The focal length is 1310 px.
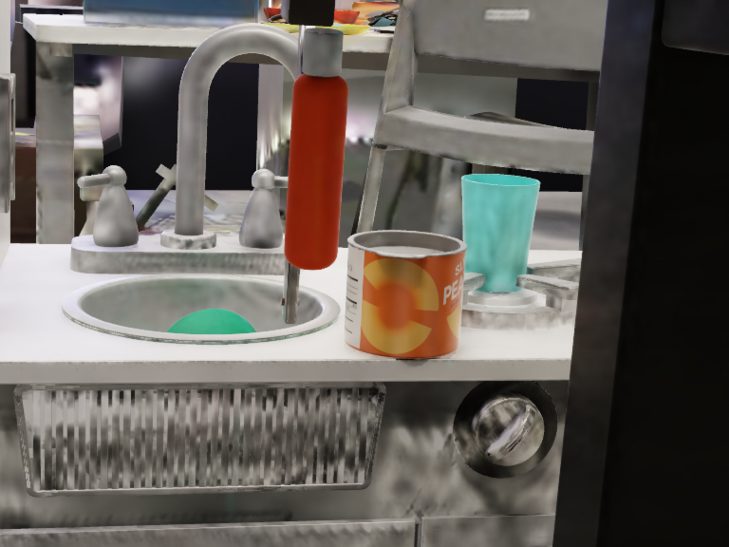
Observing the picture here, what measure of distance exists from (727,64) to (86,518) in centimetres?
42.2

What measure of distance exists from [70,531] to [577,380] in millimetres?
319

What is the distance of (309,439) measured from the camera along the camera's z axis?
27.55 inches

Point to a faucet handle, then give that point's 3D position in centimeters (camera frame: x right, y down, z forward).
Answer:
(258,209), at (-7.2, -4.4, 89.1)

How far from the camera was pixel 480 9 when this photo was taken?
6.239ft

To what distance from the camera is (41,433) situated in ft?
2.209

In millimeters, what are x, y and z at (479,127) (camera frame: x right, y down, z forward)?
(169, -213, 1911)

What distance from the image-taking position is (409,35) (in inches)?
78.71

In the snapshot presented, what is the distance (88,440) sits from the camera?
67.9cm

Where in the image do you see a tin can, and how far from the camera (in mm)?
[387,310], 692 mm

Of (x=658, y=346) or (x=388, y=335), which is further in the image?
(x=388, y=335)

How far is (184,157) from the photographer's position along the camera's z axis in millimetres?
876

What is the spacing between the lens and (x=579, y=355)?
0.493 m

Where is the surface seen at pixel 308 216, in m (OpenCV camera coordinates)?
(-0.021, -0.021, 0.487)

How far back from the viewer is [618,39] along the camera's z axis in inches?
18.19

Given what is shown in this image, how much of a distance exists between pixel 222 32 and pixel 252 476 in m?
0.313

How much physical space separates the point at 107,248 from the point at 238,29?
16.9 cm

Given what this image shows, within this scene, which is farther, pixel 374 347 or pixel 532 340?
pixel 532 340

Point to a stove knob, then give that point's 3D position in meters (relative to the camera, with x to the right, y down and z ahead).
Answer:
(501, 439), at (0.075, 0.090, 0.712)

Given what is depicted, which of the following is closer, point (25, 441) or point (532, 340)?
point (25, 441)
